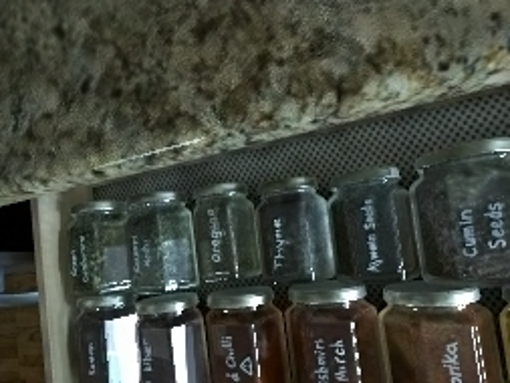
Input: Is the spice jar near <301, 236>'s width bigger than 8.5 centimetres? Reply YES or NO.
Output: NO
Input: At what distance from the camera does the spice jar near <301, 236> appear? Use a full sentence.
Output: The spice jar near <301, 236> appears at a camera distance of 26.8 centimetres.
